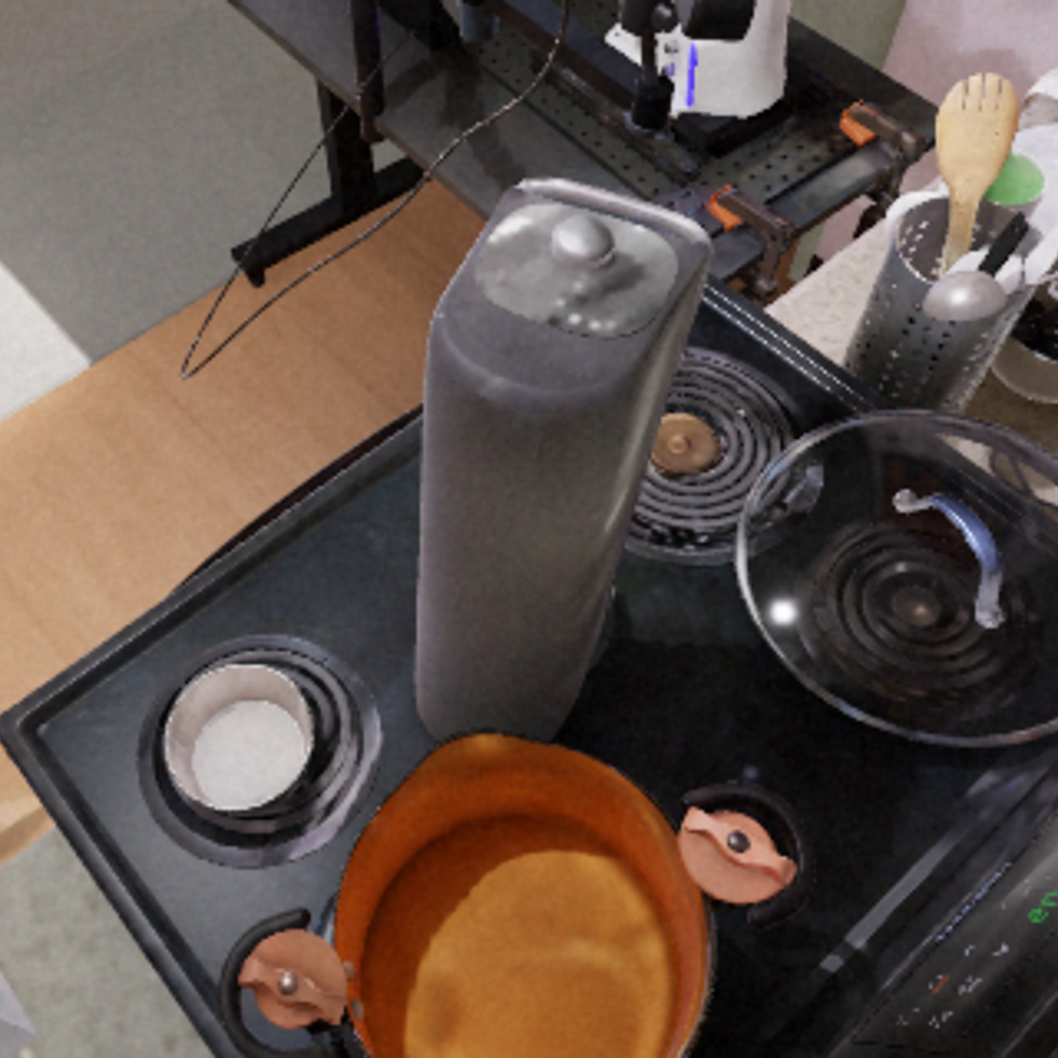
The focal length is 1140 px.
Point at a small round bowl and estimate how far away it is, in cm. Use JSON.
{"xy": [223, 745], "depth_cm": 86.4}
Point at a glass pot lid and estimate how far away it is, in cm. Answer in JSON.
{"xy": [967, 643], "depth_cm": 83.7}
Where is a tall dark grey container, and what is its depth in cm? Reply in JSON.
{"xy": [524, 371], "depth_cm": 53.4}
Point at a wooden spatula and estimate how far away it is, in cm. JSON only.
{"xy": [963, 173], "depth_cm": 93.9}
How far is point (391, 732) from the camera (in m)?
0.88
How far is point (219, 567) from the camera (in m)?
0.95
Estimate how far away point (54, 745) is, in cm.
88.7
